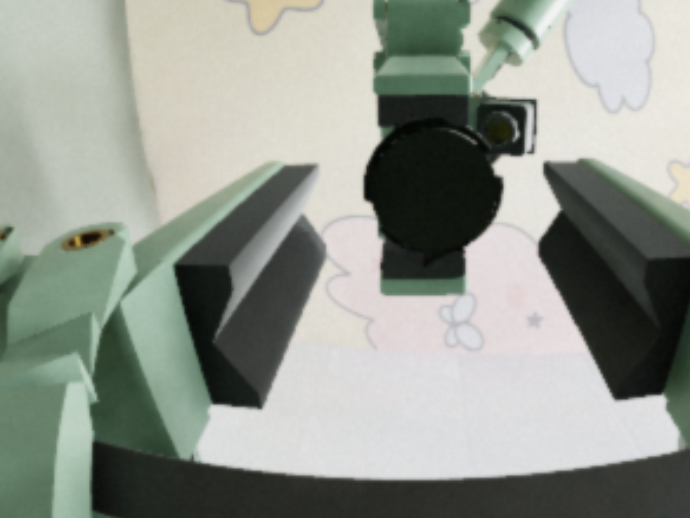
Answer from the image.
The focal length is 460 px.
[request] How far off is the spot at (596, 294) from whoever took this picture, in inches? Digits only.
[reply] 2.6
[request] How far off is the black stopper at (433, 169) from whoever took this picture, in inches? Digits only.
[reply] 4.1
[request] How far off is the spot at (438, 218) from whoever took this picture, in inches? Digits only.
[reply] 4.3
[request] How far off is the spot at (424, 169) from whoever took this picture, in inches? Digits only.
[reply] 4.2
[request] How far off is the spot at (445, 199) from whoever took this picture, in inches? Digits only.
[reply] 4.2
[request] How far off is the spot at (86, 384) from whoever took this picture, in inches? Digits only.
[reply] 1.1
[request] Quick one: depth of the spot at (81, 209), in inches? Digits only.
[reply] 17.2
